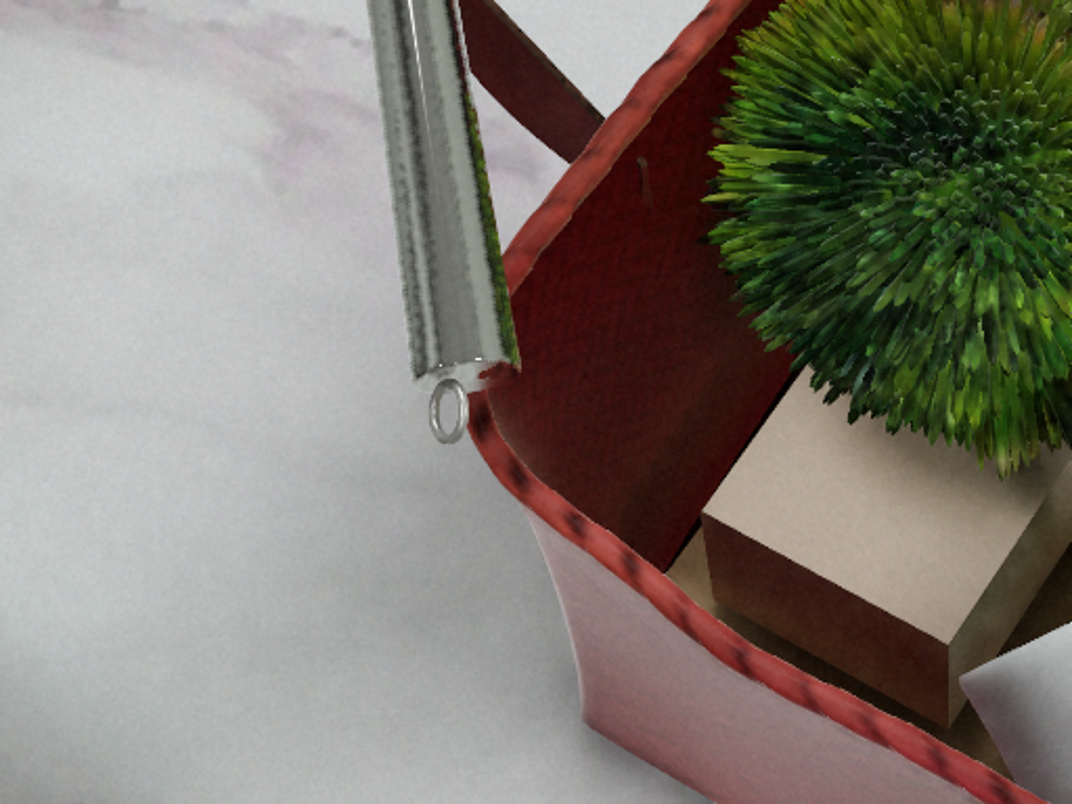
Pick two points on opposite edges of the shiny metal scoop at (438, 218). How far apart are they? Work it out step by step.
Real span ~ 1.9 cm
Opposite edges: (394, 224), (493, 212)
Span in the image = sqrt((493 - 394)**2 + (224 - 212)**2) = 100 px
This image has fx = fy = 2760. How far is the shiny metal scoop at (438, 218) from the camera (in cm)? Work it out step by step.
Distance = focal length * real span / span in the image = 2760 * 1.9 / 100 = 52.4 cm
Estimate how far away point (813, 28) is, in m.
0.580
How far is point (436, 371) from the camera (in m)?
0.508
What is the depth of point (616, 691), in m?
0.659
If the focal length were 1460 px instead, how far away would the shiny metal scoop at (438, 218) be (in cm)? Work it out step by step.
Distance = focal length * real span / span in the image = 1460 * 1.9 / 100 = 27.7 cm
